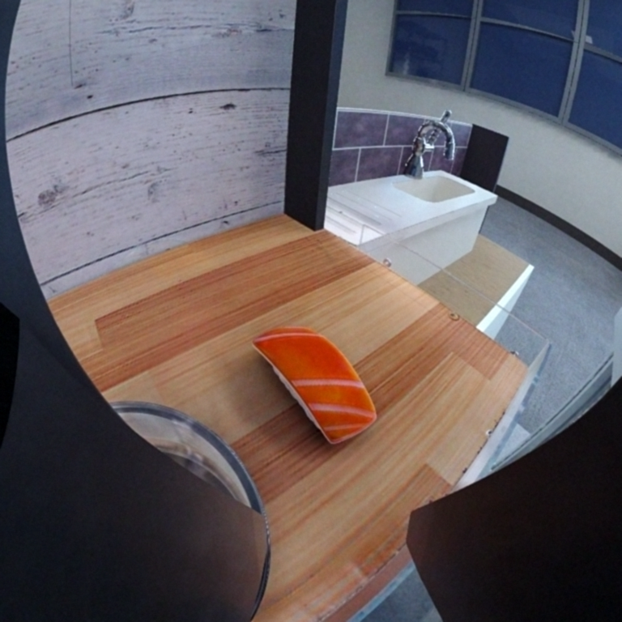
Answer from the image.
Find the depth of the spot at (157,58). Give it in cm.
approx. 14.1 cm

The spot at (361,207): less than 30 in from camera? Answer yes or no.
yes

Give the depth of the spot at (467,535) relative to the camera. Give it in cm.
approx. 4.0 cm

